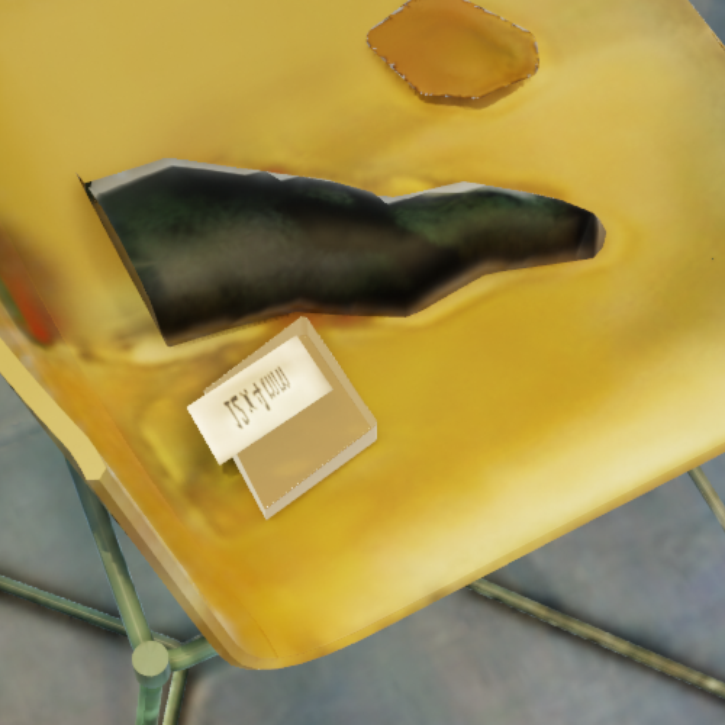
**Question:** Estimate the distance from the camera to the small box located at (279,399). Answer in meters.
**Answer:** 1.25 m

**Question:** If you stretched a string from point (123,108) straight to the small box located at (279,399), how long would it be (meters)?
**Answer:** 0.21 m

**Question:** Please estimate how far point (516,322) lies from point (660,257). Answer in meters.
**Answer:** 0.08 m

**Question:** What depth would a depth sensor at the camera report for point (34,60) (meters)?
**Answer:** 1.36 m

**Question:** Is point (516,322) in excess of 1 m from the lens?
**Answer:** Yes

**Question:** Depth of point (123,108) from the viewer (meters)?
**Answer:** 1.36 m

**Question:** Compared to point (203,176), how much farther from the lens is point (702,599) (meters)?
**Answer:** 0.69 m

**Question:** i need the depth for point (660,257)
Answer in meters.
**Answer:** 1.31 m

